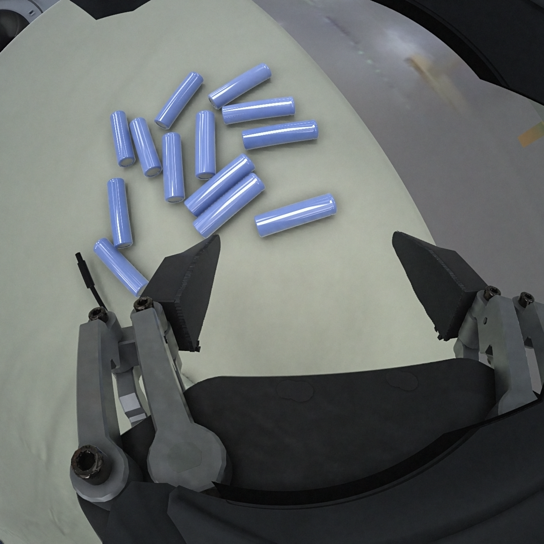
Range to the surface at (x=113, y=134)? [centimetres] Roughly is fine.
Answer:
23 cm
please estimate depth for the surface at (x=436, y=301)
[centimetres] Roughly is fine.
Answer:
9 cm
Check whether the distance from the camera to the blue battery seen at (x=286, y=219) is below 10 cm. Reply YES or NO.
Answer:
NO
